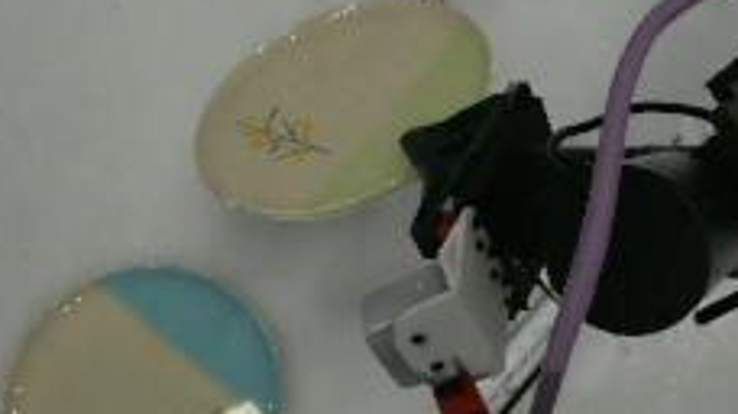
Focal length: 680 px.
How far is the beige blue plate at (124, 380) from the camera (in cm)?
50.8
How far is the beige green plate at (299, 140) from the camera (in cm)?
45.1
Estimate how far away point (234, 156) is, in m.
0.454
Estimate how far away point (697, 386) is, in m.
0.539
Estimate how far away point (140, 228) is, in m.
0.555
